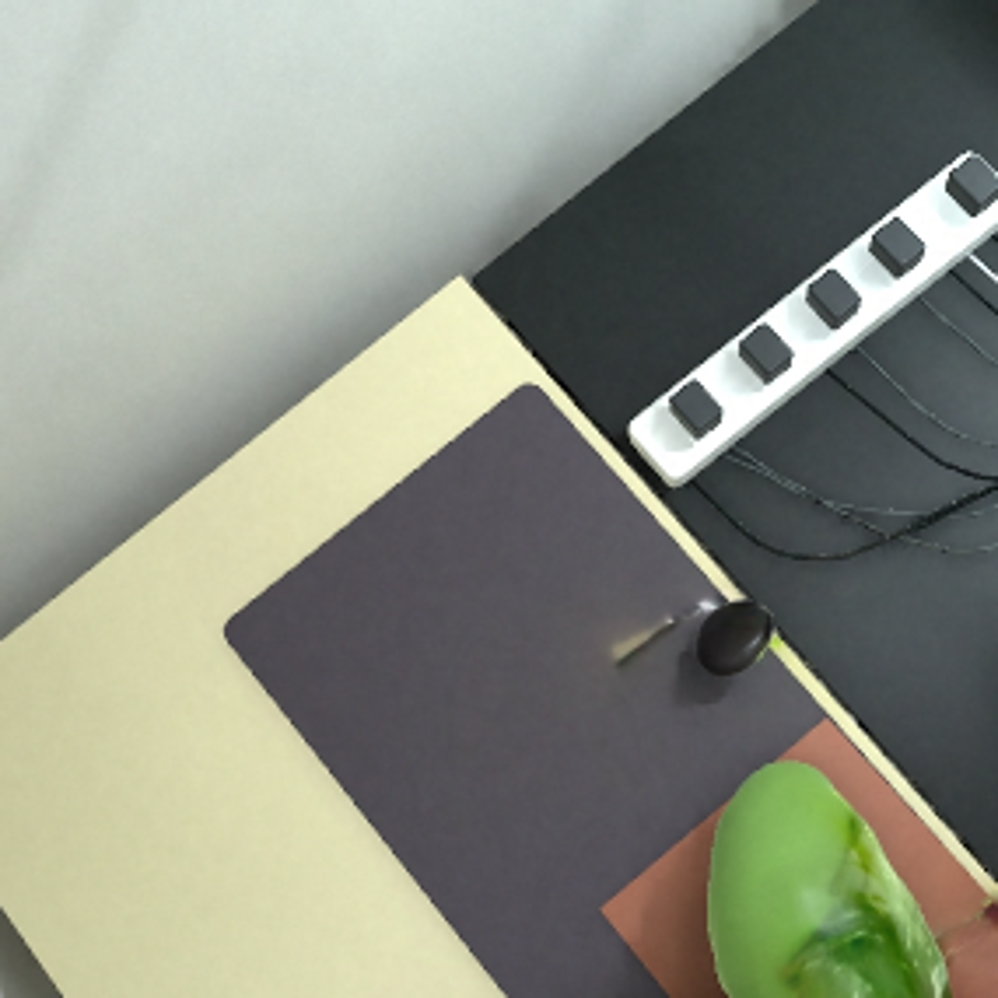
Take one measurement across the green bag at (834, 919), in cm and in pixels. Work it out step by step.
True size: about 13.6 cm
Opposite edges: (725, 987), (899, 879)
Size in pixels = sqrt((899 - 725)^2 + (987 - 879)^2) = 205 px
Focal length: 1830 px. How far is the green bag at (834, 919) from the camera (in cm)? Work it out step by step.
Distance = focal length * true size / size in pixels = 1830 * 13.6 / 205 = 121.4 cm
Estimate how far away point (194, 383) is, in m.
1.388
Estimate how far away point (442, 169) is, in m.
1.374
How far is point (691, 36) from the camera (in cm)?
147.7
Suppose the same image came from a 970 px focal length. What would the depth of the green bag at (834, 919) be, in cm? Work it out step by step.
Distance = focal length * true size / size in pixels = 970 * 13.6 / 205 = 64.4 cm
